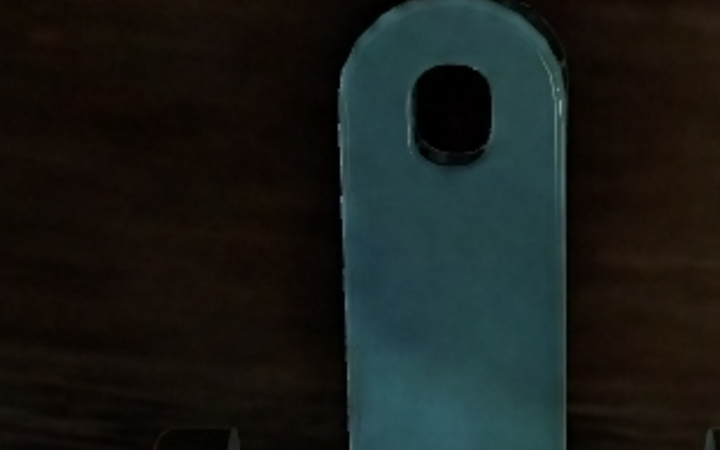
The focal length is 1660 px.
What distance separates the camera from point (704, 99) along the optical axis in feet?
0.520

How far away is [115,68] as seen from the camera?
0.157 metres

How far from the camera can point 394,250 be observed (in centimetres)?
15.8

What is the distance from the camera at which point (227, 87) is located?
0.159 meters

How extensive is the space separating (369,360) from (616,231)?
0.097ft

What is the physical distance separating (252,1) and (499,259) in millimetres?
33

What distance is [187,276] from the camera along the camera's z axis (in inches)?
6.95

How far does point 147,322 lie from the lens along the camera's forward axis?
0.596 feet

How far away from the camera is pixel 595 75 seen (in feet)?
0.514

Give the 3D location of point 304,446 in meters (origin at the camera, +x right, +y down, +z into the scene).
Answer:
(-0.006, 0.026, 0.196)

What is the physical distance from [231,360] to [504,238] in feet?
0.140

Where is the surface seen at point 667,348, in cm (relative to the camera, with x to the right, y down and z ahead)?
(3.4, 1.4, 18.3)

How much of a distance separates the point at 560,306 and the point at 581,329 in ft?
0.077

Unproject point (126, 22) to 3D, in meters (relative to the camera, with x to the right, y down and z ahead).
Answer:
(-0.021, -0.019, 0.154)

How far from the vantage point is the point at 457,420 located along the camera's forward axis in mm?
165

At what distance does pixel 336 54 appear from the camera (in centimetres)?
15.6
